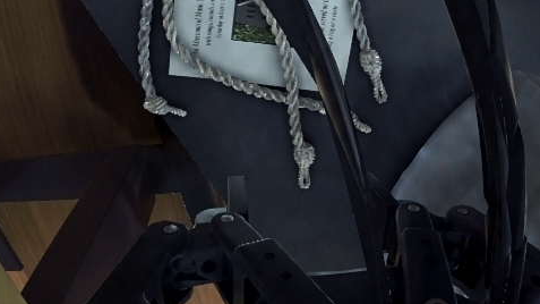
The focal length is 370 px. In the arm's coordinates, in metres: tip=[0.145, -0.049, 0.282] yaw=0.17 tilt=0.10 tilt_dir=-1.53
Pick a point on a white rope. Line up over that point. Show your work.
White rope: pixel (293, 101)
Spot straight below the gripper: (263, 81)
Gap right in the image ≈ 0.029 m
Gap up in the image ≈ -0.015 m
Image right, in the arm's axes = (cos(yaw), sin(yaw)) = (cos(0.17), sin(0.17)) = (0.986, 0.169)
Image up, in the arm's axes = (-sin(yaw), cos(yaw)) = (-0.169, 0.986)
Move = gap right * image right + gap up * image up = 0.029 * (0.986, 0.169) + (-0.015) * (-0.169, 0.986) = (0.031, -0.010) m
New position = tip + move = (0.145, -0.049) + (0.031, -0.010) = (0.176, -0.059) m
Length of the move = sqrt(0.031^2 + (-0.010)^2) = 0.033 m
Lined up before the move (within 0.02 m)? 0.033 >= 0.02, so no
